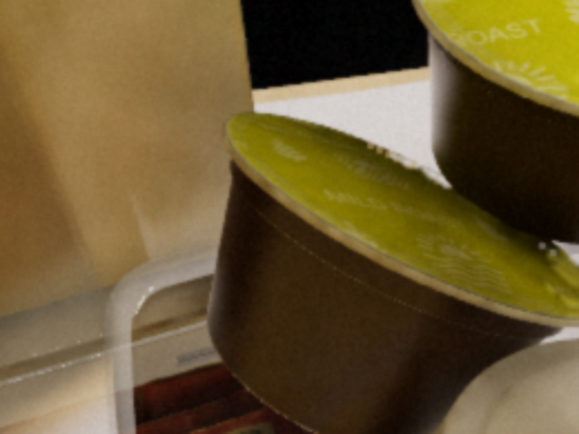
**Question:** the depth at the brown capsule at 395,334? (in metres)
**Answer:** 0.074 m.

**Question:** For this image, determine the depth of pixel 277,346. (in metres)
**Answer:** 0.080 m.

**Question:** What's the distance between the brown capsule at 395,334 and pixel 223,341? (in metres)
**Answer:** 0.024 m.

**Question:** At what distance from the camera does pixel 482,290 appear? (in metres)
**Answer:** 0.069 m.

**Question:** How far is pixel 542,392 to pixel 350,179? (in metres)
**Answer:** 0.032 m.

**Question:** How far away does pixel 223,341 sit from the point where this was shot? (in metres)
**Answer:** 0.088 m.

